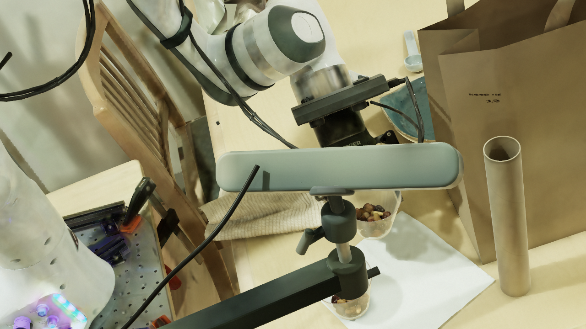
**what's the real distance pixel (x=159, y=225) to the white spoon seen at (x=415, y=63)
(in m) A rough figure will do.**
About 0.6 m.

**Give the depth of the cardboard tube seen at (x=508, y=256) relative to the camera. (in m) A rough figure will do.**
About 1.0 m.

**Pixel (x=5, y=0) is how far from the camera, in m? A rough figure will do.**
About 1.9 m.

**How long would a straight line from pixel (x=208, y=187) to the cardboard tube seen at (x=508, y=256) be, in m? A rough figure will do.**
About 1.0 m.

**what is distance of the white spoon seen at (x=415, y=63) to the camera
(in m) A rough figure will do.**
About 1.5 m.

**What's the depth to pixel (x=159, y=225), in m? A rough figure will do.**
About 1.4 m.

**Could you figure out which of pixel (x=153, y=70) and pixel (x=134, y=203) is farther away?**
Pixel (x=153, y=70).

